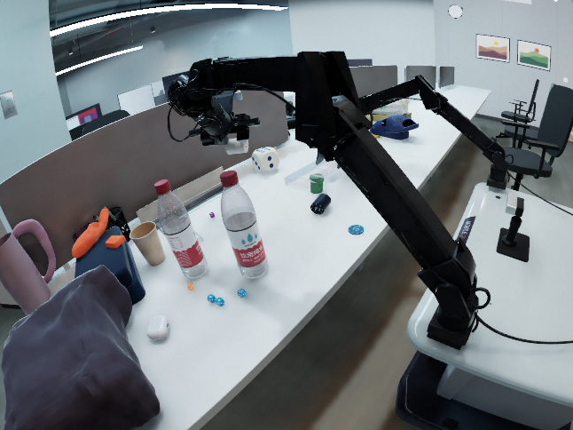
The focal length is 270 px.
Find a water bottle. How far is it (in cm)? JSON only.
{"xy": [231, 199], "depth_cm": 44.0}
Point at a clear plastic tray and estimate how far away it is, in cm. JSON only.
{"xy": [310, 175], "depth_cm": 80.0}
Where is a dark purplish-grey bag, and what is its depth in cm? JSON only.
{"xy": [87, 363], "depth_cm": 19.8}
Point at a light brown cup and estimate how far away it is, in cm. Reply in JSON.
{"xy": [142, 240], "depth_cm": 52.9}
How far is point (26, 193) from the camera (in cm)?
41.5
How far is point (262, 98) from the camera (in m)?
1.06
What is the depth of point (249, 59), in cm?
31.4
